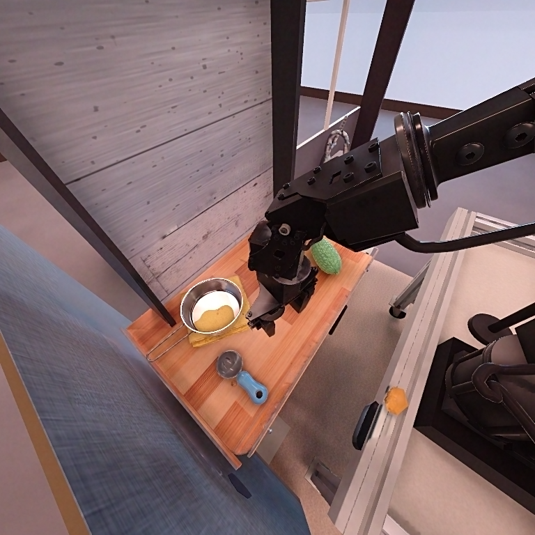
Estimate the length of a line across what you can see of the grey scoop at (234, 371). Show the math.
True span ≈ 8.3 cm
Opposite edges: (220, 353), (260, 404)
Apparent span = √((260 - 220)² + (404 - 353)²) = 65 px
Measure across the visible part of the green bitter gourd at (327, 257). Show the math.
True span ≈ 4.1 cm
Opposite edges: (317, 264), (337, 251)
Apparent span = √((337 - 317)² + (264 - 251)²) = 24 px
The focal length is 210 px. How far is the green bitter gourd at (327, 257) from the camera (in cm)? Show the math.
Depth = focal length × true span / apparent span = 210 × 4.1 / 24 = 35.9 cm
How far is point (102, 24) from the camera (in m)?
0.168
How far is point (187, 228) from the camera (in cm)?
33.1
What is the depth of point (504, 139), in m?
0.081
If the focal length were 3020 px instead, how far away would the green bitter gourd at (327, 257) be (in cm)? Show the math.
Depth = focal length × true span / apparent span = 3020 × 4.1 / 24 = 515.9 cm
